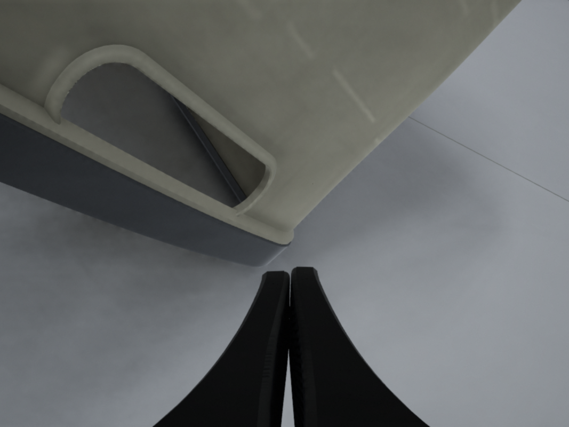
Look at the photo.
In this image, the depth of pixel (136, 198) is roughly 15.1 centimeters.
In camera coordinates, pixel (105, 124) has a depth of 30.2 centimeters.
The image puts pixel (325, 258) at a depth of 28.5 centimeters.
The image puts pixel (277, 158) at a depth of 18.5 centimeters.
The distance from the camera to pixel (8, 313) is 21.0 centimeters.
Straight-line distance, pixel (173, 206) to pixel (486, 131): 35.9 centimeters.
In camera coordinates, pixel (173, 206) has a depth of 16.3 centimeters.
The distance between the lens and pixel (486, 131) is 44.4 centimeters.
